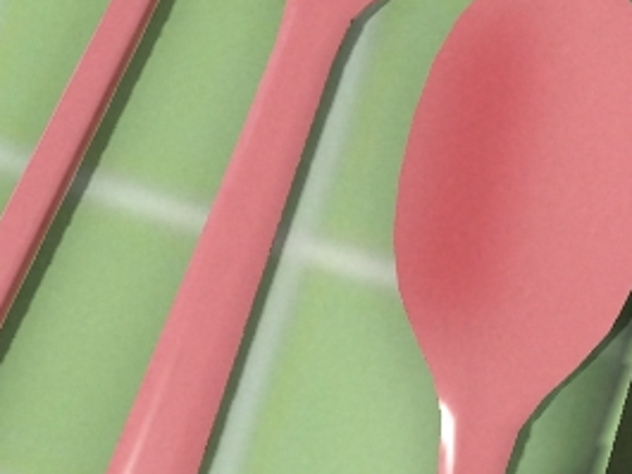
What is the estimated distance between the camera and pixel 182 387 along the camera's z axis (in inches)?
6.62

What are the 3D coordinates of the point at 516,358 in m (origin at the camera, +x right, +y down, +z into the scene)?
(0.025, 0.015, 0.165)

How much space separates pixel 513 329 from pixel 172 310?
0.044 metres

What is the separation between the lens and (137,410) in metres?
0.169

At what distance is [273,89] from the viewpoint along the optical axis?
0.171 m

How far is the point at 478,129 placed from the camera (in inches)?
6.67

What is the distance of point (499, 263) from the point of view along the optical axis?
6.61 inches

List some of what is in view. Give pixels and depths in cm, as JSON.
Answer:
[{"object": "pink spoon", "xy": [504, 196], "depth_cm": 16.9}, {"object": "pink chopstick", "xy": [20, 227], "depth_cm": 16.9}]

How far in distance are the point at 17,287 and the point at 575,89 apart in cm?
7.8

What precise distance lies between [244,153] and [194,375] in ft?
0.097

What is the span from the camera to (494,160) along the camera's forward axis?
169 millimetres

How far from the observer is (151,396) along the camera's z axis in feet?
0.552

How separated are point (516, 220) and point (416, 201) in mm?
13

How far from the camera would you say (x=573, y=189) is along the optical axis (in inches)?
6.62

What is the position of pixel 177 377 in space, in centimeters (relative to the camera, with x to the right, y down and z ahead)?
(-1.8, 1.8, 16.8)
